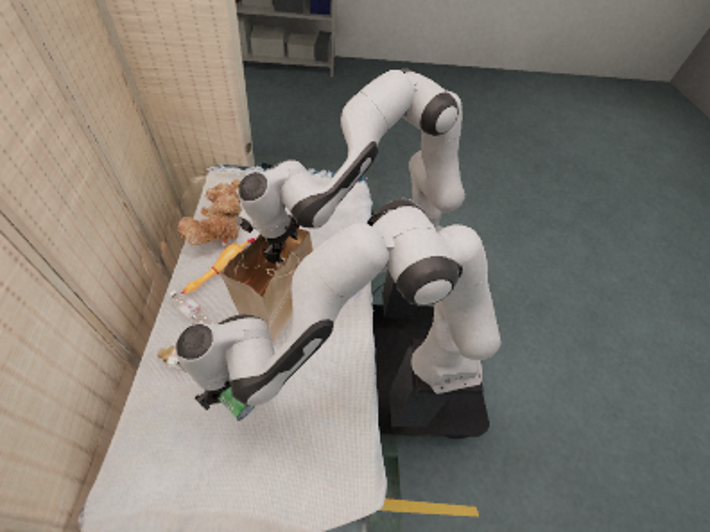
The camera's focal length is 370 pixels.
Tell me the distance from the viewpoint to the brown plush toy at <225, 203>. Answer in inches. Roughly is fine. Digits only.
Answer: 54
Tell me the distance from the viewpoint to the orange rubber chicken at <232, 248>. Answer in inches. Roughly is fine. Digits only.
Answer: 54
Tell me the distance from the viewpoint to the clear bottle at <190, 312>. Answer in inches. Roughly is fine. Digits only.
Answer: 47
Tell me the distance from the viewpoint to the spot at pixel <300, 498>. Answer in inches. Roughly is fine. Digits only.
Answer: 38
